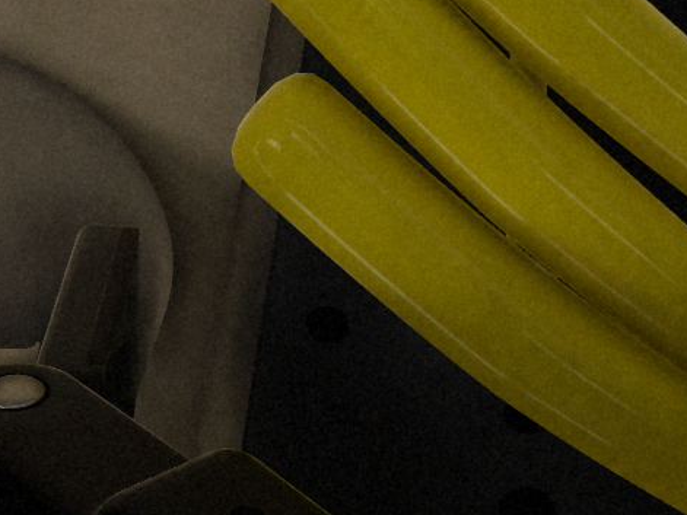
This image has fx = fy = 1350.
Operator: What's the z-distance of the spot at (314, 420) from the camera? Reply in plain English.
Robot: That's 268mm.
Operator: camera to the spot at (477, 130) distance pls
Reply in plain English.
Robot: Its depth is about 133mm.
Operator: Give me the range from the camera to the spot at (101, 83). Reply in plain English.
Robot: That's 271mm.
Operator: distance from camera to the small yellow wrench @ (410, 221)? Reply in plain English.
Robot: It's roughly 135mm from the lens.
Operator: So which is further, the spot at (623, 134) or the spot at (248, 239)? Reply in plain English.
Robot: The farther one is the spot at (248, 239).
